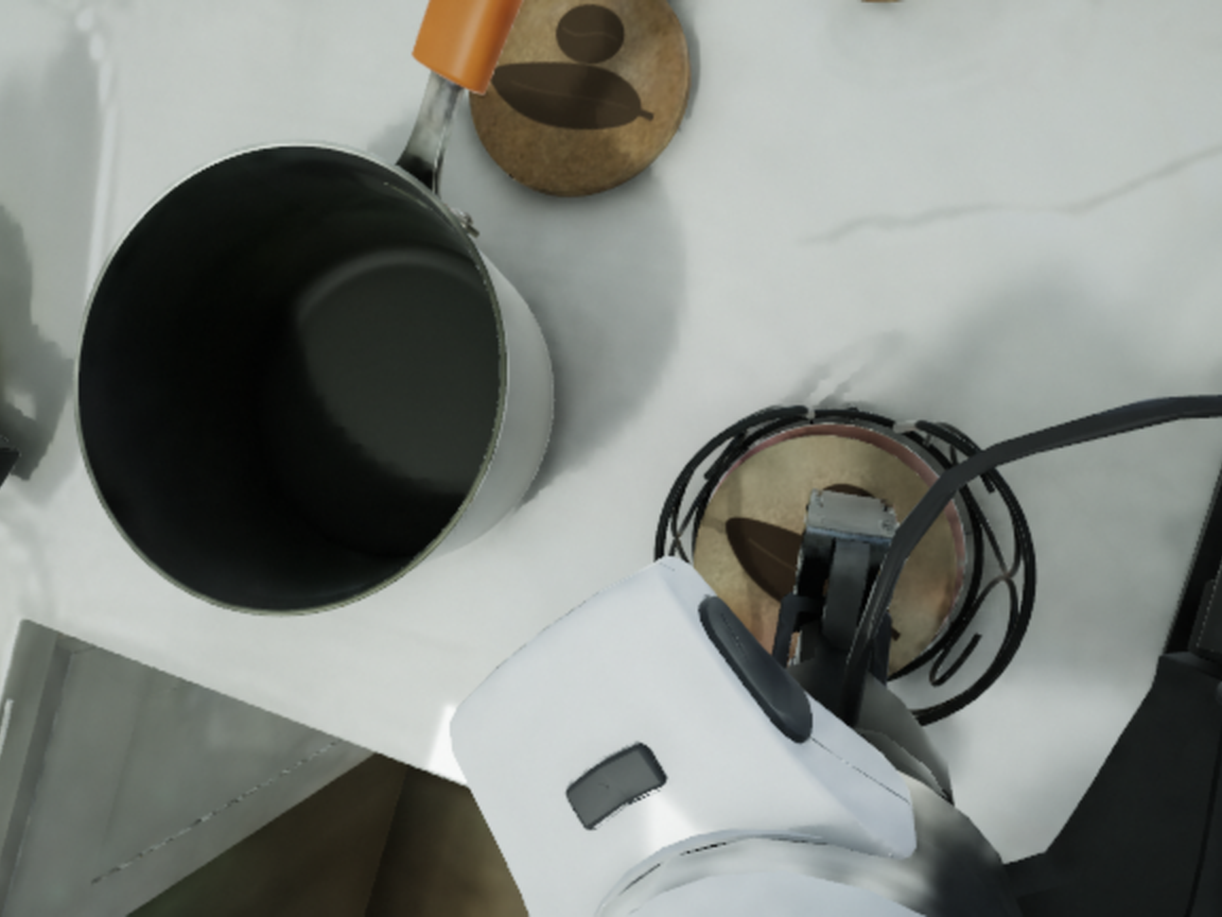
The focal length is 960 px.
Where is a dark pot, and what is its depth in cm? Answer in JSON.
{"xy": [268, 310], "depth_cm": 44.9}
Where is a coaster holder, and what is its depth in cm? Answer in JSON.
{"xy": [1023, 538], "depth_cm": 30.8}
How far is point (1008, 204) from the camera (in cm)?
38.6
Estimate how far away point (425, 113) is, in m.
0.33
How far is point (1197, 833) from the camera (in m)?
0.19
